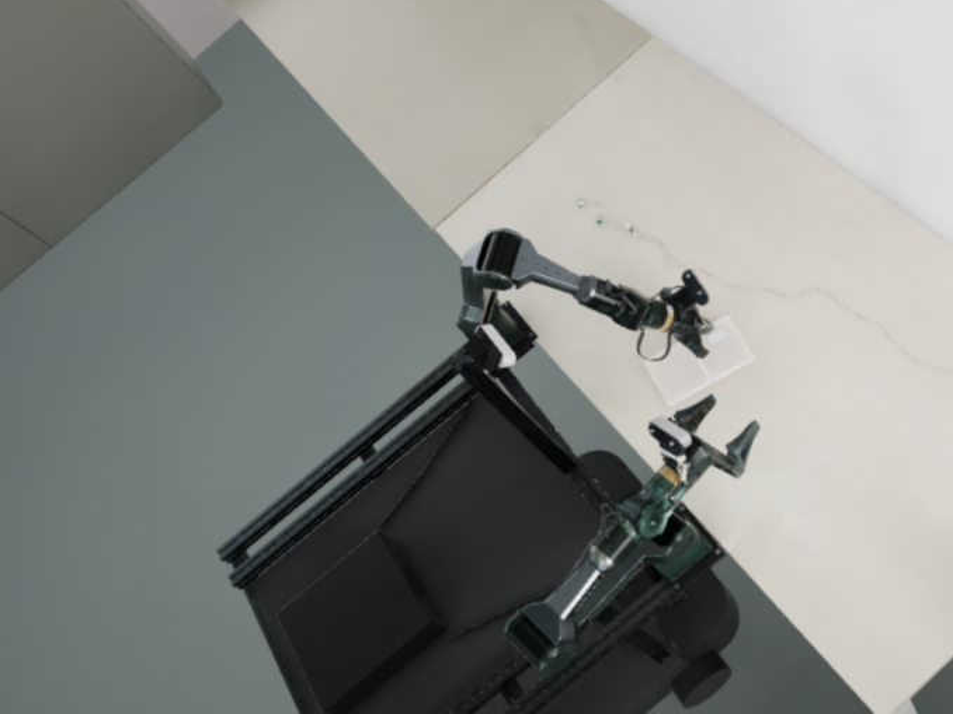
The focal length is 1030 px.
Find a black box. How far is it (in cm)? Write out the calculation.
Pixel: (364, 631)
Opposite edges: (303, 670), (415, 577)
Span in the image = √((415 - 303)² + (670 - 577)²) = 146 px
Actual span ≈ 26.9 cm
Depth = focal length × actual span / span in the image = 1030 × 26.9 / 146 = 189.8 cm
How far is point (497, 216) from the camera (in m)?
2.38
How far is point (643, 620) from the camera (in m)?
1.82
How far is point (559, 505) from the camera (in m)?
1.99
